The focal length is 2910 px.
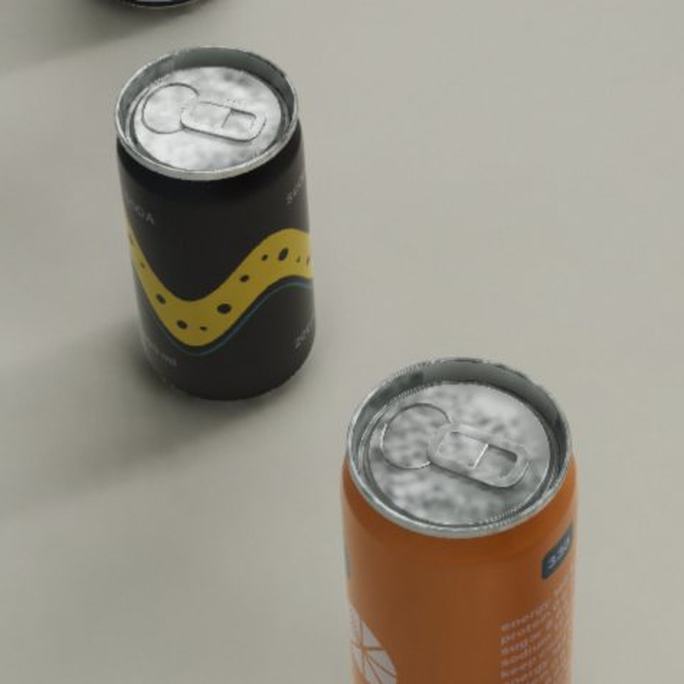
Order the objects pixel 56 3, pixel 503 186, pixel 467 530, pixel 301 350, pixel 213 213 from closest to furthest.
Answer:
pixel 467 530
pixel 213 213
pixel 301 350
pixel 503 186
pixel 56 3

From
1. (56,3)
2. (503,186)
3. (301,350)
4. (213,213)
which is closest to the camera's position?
(213,213)

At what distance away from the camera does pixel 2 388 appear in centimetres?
89.1

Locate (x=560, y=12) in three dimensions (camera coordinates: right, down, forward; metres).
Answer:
(0.075, -0.112, 0.991)

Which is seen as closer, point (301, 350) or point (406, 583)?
point (406, 583)

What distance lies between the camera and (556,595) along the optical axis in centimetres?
70.2

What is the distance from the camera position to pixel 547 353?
89.2cm

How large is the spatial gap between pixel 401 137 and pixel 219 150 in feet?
0.492

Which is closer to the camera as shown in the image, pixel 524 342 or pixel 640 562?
pixel 640 562

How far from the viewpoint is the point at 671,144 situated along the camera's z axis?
948 millimetres

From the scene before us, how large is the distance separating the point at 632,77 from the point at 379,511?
33.3 cm

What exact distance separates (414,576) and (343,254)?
255 mm

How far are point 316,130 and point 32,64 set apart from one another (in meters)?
0.103

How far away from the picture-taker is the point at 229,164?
81.2 centimetres

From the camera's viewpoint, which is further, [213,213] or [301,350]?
[301,350]

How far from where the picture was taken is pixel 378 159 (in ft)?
3.113

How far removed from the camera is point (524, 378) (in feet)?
2.286

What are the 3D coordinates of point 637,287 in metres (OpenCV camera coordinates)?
(0.092, -0.017, 0.908)

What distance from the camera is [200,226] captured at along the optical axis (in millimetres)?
819

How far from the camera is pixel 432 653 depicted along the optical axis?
2.303ft

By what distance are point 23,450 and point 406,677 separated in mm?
201

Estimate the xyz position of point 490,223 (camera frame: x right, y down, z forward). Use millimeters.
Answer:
(47, -38, 928)

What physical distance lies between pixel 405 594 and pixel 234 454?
0.190m
